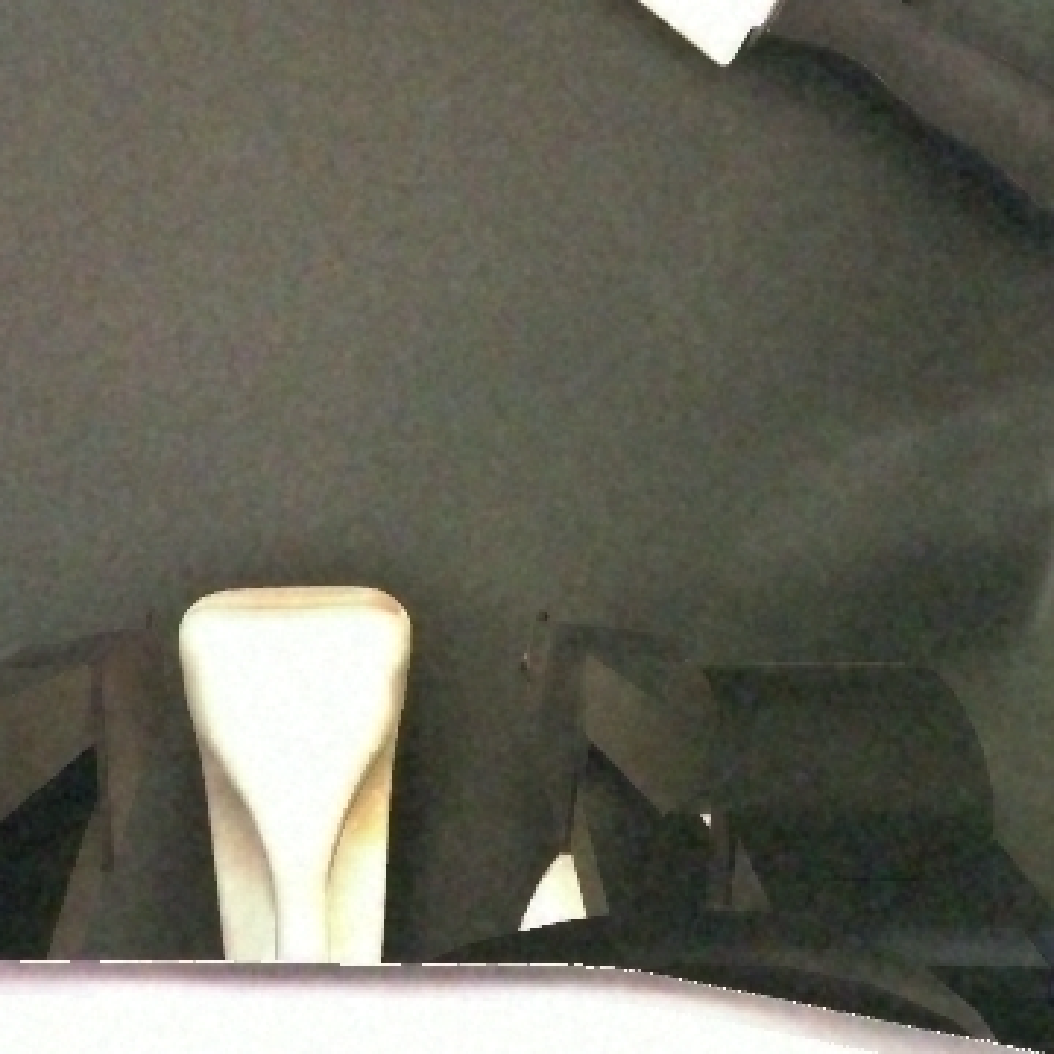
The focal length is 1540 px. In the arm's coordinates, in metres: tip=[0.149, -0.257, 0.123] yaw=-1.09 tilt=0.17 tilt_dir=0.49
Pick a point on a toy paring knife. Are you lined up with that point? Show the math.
Toy paring knife: pixel (897, 54)
Going straight down, the gripper lands at: (346, 636)
Gap right in the image ≈ 0.074 m
Gap up in the image ≈ 0.081 m
Image right, in the arm's axes = (cos(yaw), sin(yaw)) = (cos(-1.09), sin(-1.09)) = (0.462, -0.887)
Image up, in the arm's axes = (-sin(yaw), cos(yaw)) = (0.887, 0.462)
Move = gap right × image right + gap up × image up = 0.074 × (0.462, -0.887) + 0.081 × (0.887, 0.462) = (0.106, -0.028) m
Goal = tip + move = (0.149, -0.257) + (0.106, -0.028) = (0.255, -0.285) m
Distance to move = √(0.106² + (-0.028)²) = 0.110 m
Lined up (within 0.02 m)? 0.110 ≥ 0.02, so no
